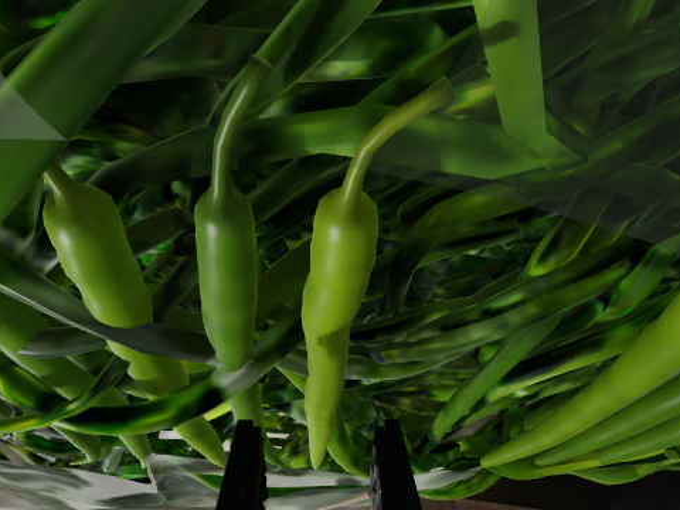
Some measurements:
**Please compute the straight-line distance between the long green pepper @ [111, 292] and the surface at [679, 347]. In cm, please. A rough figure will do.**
Somewhere around 15 centimetres.

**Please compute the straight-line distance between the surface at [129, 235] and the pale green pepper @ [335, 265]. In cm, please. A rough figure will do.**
Somewhere around 6 centimetres.

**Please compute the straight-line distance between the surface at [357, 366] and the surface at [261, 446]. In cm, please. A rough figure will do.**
Somewhere around 5 centimetres.

